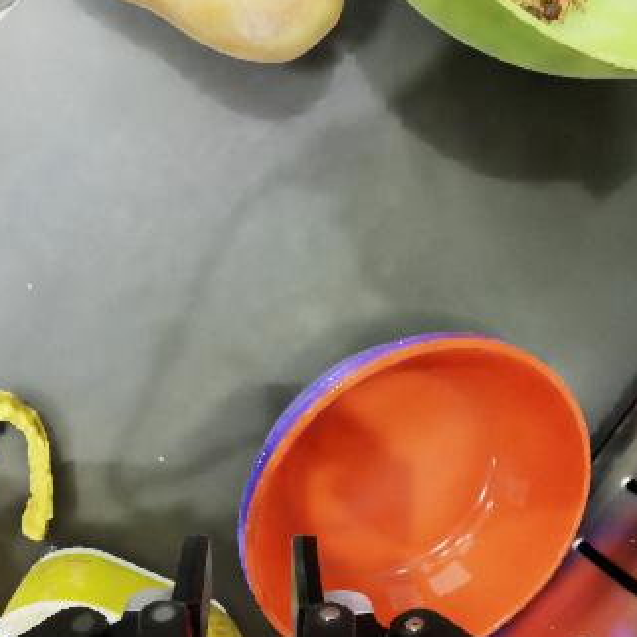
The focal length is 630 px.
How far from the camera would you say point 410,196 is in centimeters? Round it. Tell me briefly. It's about 26 cm away.
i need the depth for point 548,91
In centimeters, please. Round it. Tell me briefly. The depth is 27 cm.
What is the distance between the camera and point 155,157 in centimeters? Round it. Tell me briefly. About 23 cm.
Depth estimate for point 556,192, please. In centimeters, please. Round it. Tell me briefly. 27 cm from the camera.
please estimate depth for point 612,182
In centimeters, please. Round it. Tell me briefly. Maybe 28 cm.
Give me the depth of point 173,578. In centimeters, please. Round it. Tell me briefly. It's roughly 26 cm from the lens.
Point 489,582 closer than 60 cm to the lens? yes
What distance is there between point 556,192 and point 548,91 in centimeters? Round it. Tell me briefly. I get 5 cm.
